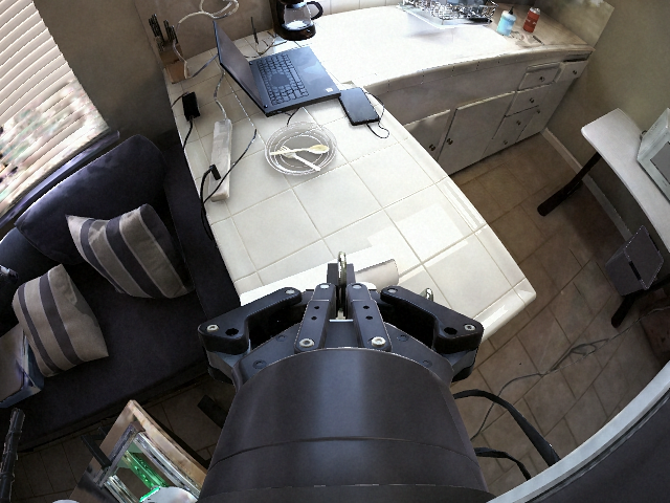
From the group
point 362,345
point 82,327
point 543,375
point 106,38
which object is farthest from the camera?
point 543,375

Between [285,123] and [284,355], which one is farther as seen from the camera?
[285,123]

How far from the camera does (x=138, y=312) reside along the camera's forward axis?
108.7 centimetres

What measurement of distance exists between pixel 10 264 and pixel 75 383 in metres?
0.62

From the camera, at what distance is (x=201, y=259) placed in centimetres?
100.3

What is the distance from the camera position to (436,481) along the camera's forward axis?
4.2 centimetres

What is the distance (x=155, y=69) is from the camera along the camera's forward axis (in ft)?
3.16

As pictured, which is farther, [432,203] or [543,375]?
[543,375]

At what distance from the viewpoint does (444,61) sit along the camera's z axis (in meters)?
0.96

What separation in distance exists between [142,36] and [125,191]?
24.39 inches

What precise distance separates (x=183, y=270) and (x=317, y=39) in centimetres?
102.0

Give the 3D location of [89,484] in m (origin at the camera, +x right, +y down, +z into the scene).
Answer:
(-0.752, 0.713, 0.541)

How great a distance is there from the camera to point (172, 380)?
1.02 meters

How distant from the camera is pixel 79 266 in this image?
3.844 ft

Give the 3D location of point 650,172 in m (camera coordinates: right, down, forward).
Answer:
(1.716, -0.430, 1.021)

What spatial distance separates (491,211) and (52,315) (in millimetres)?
2363

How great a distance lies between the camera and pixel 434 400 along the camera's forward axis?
0.07 meters
